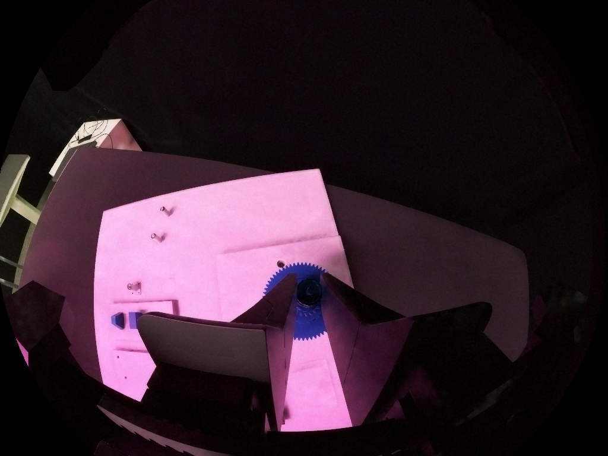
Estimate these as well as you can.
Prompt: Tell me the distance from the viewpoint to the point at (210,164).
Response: About 30.9 cm

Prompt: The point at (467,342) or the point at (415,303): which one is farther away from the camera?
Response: The point at (415,303)

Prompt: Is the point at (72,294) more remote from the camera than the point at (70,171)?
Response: No

